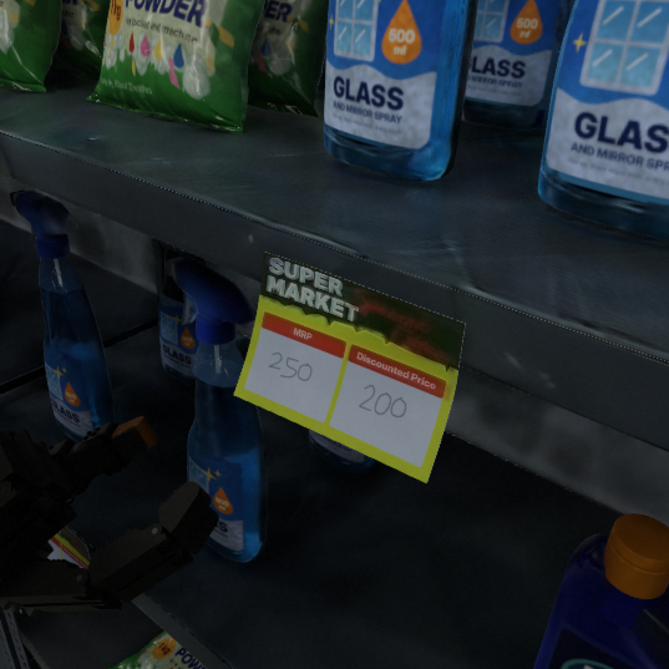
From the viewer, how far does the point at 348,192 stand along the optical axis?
334 millimetres

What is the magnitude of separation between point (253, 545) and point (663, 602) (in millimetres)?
345

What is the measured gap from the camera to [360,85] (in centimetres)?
34.5

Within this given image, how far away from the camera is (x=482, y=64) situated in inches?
18.58

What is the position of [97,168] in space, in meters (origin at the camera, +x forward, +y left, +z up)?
(0.359, 0.135, 0.095)

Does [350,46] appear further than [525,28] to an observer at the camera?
No

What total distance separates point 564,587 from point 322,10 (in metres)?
0.437

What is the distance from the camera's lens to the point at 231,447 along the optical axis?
0.533 metres

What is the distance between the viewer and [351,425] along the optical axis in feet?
0.915

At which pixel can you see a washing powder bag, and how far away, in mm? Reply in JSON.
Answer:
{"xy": [162, 42], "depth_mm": 432}

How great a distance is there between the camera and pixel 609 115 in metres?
0.273

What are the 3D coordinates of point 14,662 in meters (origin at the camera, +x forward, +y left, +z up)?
(1.012, 0.504, -0.515)

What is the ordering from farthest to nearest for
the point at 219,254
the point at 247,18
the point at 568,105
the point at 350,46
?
the point at 247,18 → the point at 350,46 → the point at 219,254 → the point at 568,105

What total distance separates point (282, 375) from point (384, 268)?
76 mm

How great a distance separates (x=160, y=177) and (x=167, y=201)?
22 mm

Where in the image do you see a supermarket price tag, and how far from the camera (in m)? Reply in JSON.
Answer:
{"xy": [365, 353], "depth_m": 0.274}

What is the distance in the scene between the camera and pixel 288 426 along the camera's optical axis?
0.781 metres

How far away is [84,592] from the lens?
0.388 m

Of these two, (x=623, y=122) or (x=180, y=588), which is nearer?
(x=623, y=122)
